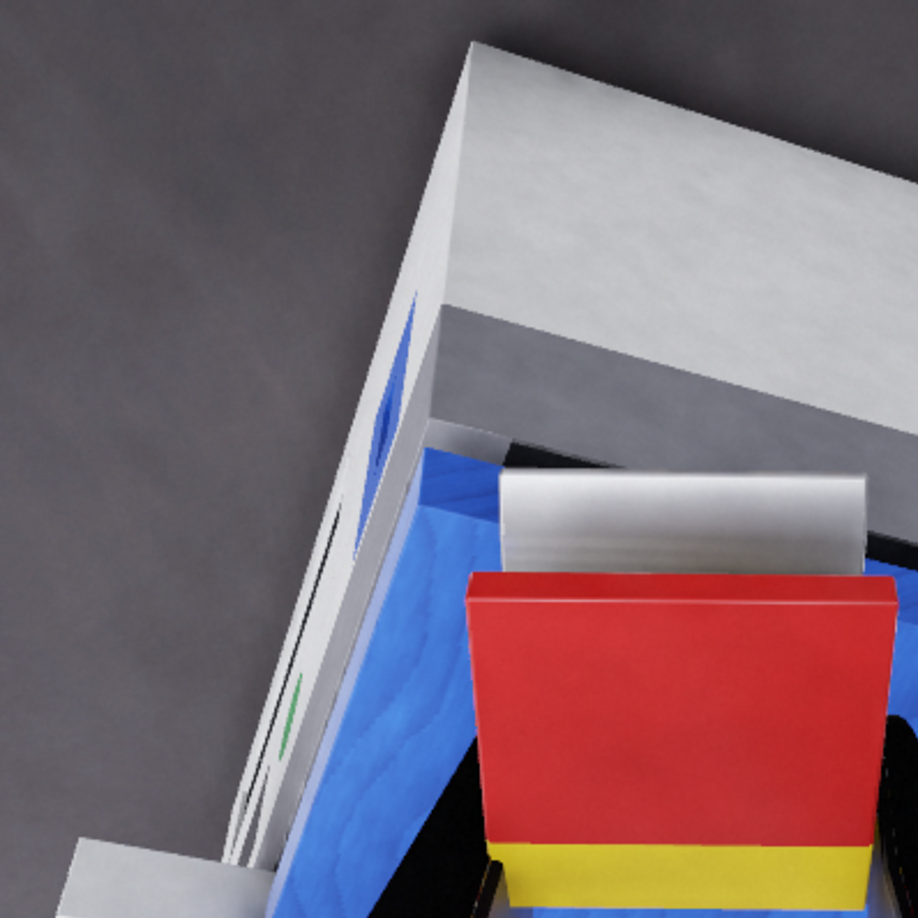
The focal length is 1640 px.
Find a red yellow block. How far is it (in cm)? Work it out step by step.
Pixel: (743, 755)
Endpoints: (679, 908), (683, 470)
Size in the image = √((683 - 679)² + (908 - 470)²) = 438 px
Actual size ≈ 3.0 cm
Distance from the camera = focal length · actual size / size in the image = 1640 · 3.0 / 438 = 11.2 cm
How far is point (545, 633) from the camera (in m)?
0.099
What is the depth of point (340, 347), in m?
0.278
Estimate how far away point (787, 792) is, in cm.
10.7
